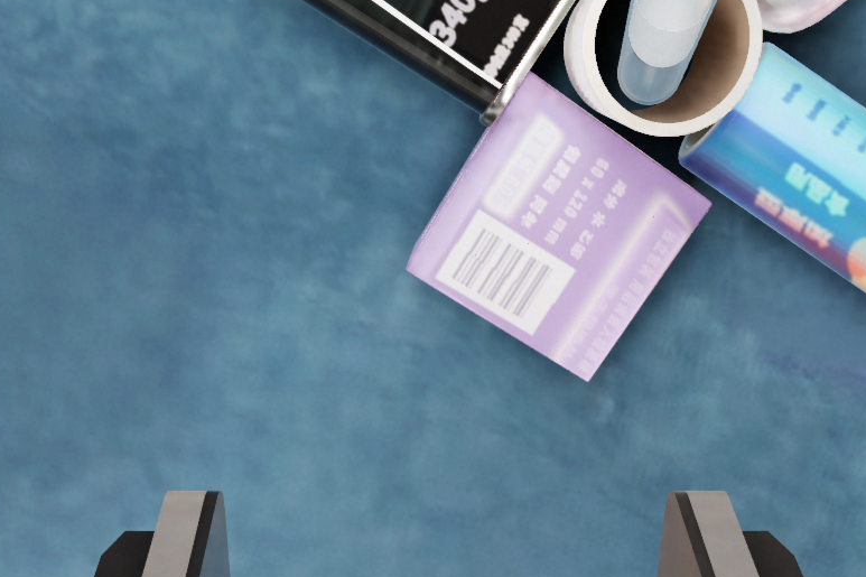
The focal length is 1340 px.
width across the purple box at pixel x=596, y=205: 6.9 cm
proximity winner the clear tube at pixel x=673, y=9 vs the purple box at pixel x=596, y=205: the clear tube
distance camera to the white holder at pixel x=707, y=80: 38.5 cm
